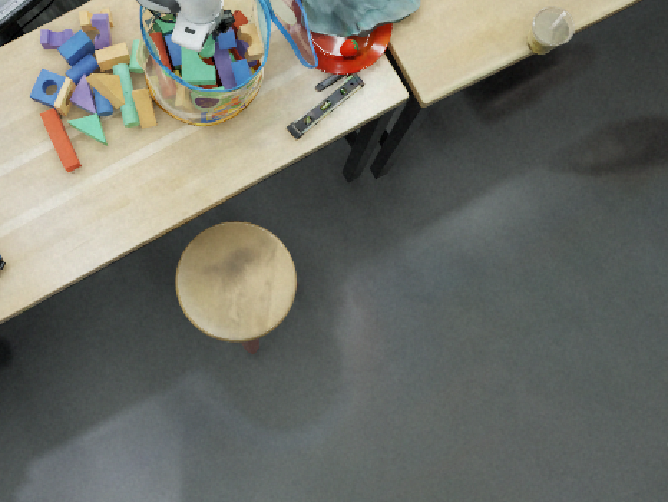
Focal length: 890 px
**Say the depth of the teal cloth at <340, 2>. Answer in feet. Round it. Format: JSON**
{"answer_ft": 7}

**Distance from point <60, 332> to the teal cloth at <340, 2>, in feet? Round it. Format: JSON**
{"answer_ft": 5}

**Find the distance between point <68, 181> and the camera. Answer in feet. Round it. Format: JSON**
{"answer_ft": 7}

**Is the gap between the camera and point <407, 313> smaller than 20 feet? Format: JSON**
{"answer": true}

